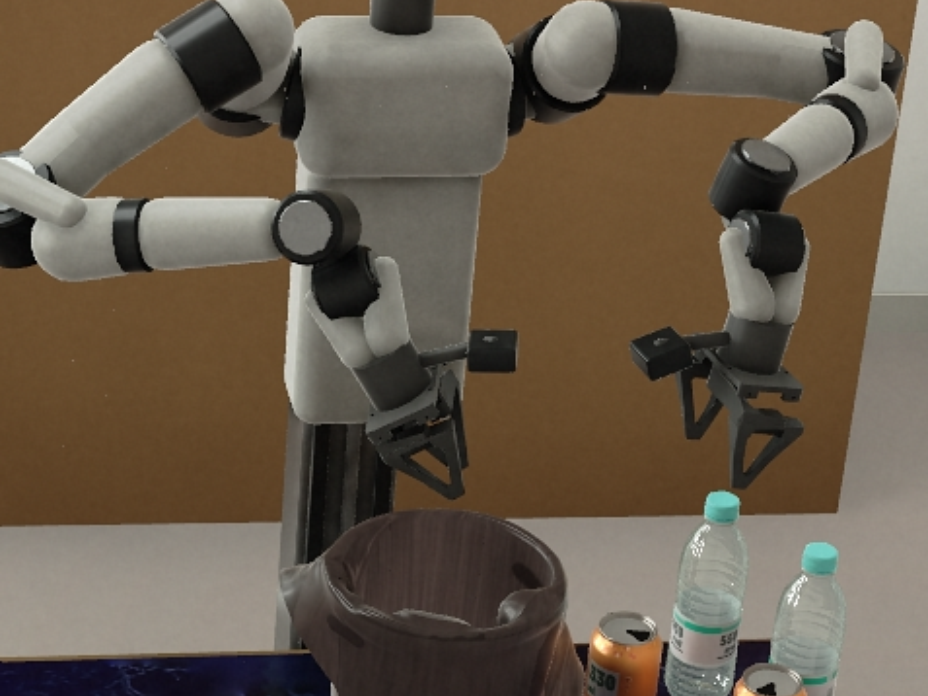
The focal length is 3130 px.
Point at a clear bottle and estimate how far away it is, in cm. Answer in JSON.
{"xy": [707, 665], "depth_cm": 290.7}
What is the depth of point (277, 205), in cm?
265.0
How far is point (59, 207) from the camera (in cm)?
266.2
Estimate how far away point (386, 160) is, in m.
2.915
